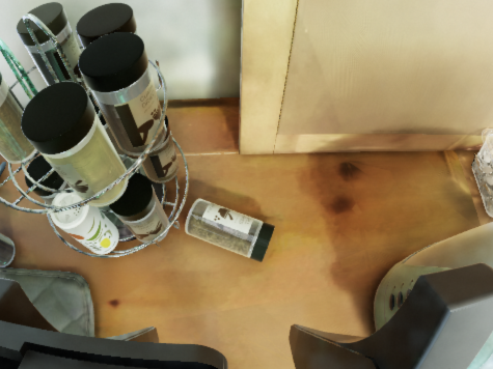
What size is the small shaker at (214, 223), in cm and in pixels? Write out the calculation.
Actual span ≈ 7.7 cm
Endpoints: (188, 214), (256, 239)
Span in pixels = √((256 − 188)² + (239 − 214)²) = 72 px
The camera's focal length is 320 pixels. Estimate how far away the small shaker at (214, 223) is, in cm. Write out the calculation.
Depth = focal length × actual span ÷ span in pixels = 320 × 7.7 ÷ 72 = 34.2 cm
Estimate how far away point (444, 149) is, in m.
0.424
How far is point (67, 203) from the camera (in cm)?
27.3
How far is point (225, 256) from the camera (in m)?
0.358
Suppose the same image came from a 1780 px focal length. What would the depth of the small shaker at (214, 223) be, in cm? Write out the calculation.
Depth = focal length × actual span ÷ span in pixels = 1780 × 7.7 ÷ 72 = 190.4 cm
